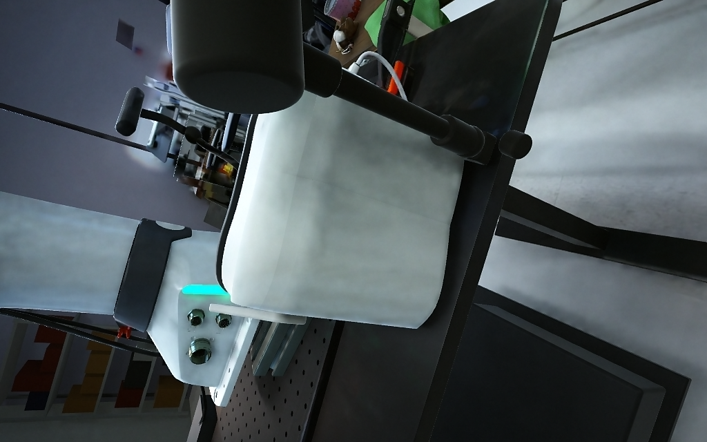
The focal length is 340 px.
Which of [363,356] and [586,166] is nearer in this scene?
[363,356]

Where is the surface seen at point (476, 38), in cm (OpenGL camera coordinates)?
(10.8, 16.0, -29.8)

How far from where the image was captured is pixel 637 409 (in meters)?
0.542

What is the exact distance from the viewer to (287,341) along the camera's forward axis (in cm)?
41.5

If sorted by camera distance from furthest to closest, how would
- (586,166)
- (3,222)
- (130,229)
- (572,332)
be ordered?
(586,166)
(572,332)
(130,229)
(3,222)

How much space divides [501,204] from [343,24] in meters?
0.604

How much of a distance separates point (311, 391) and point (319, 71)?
13.34 inches

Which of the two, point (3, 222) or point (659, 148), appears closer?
point (3, 222)

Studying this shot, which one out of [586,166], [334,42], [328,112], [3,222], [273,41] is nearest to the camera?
[273,41]

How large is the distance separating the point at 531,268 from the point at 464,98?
0.872 m

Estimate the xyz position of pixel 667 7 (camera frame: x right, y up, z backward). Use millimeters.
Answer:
(798, 542, -864)

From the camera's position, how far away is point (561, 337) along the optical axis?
2.454ft

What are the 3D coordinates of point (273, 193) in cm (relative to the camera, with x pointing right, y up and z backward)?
(-4.7, 1.6, -19.8)

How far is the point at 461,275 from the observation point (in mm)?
252

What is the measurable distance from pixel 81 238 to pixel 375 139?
316 millimetres

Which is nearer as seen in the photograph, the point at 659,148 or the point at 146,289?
the point at 146,289

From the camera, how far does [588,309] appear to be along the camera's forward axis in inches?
33.96

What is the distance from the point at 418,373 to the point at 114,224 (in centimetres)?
34.3

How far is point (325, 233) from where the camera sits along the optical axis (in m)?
0.199

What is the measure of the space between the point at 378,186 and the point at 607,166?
0.952 m

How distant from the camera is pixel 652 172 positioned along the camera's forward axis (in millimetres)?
815

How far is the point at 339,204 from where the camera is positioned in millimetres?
205

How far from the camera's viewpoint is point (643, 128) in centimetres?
85.0
